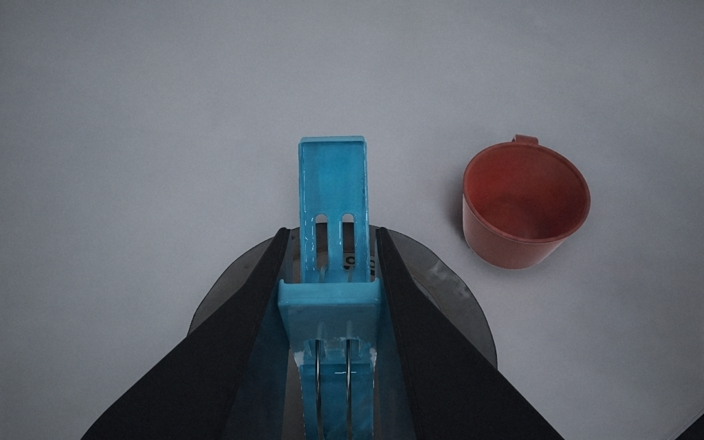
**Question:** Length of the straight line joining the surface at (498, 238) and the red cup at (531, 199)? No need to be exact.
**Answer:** 6 cm.

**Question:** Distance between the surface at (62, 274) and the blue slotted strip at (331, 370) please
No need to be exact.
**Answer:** 18 cm.

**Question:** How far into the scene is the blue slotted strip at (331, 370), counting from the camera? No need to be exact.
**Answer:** 16 cm.

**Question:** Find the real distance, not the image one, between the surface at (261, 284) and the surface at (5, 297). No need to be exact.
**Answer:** 22 cm.

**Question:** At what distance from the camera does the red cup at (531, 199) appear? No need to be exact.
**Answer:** 29 cm.

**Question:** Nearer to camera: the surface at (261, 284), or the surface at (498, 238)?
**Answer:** The surface at (261, 284).

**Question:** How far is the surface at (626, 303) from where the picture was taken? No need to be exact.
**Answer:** 27 cm.

